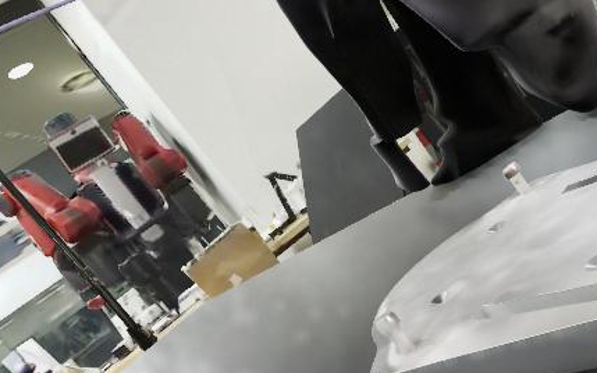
Q: If I'm looking through this camera, how far away is the point at 412,125? In centimetres, please. Reply in plain English.
A: It's 58.6cm away.
Q: In the actual world, the point at 486,103 is how far from the point at 560,340? In centimetres, please. Reply in plain English.
A: Best guess: 44.3cm.
Q: what is distance between the point at 412,125 and the point at 574,116
In centimetres, please. Reply in plain English.
A: approx 17.1cm
Q: Measure how far the point at 486,38 and the point at 397,49 are from each other. In centimetres, please. Reply in plain English.
A: 15.5cm or so.
Q: Let me know the depth of the point at 574,116. In centimetres, please. Reply in plain English.
A: 52.5cm, roughly.
Q: How far back from the lens is the point at 568,61? In centimetres, please. Reply in plain English.
A: Close to 43.2cm.
